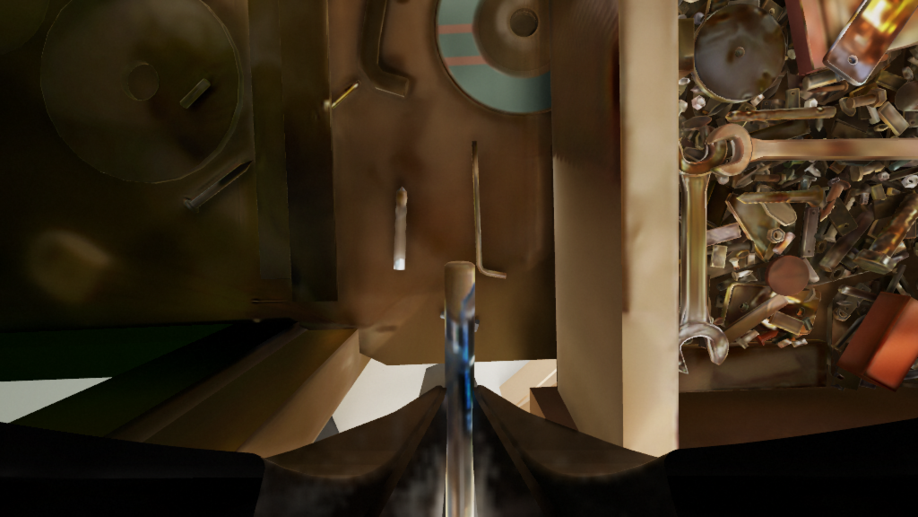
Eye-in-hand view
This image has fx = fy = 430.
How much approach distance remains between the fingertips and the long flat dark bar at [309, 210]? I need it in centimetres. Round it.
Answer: The long flat dark bar at [309, 210] is 17 cm ahead.
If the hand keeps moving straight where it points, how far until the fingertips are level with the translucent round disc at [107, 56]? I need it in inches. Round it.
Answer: Still 8 in.
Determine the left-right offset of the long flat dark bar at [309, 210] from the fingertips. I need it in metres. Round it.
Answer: 0.09 m to the left or so.
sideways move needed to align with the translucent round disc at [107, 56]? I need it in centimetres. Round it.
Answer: Probably 20 cm to the left.
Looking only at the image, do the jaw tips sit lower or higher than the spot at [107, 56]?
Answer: In the image, the jaw tips appear lower than the spot at [107, 56].
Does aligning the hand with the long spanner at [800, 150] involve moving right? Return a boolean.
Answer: true
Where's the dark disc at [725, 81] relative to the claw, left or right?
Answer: Right, I think.
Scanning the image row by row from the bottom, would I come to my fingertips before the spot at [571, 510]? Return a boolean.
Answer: False.
